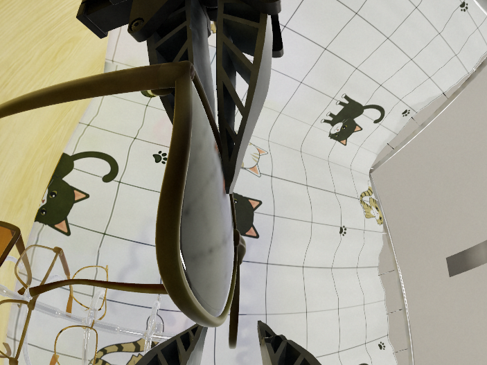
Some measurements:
[INFO] jaw tip to the thin gold wire frame glasses seen at x=71, y=345 distance: 6.0 in
[INFO] the brown slim frame glasses seen at x=14, y=310 ahead of fingertips along the approach axis: 0.7 in
[INFO] fingertips to the clear plastic display rack seen at x=92, y=312 along approach axis: 2.0 in
[INFO] left-right and up-down from the gripper's centerline to the brown slim frame glasses seen at x=14, y=310: left: 7.3 in; down: 1.9 in
[INFO] alignment offset from the tool axis to the clear plastic display rack seen at x=92, y=312: left: 4.6 in; down: 1.8 in
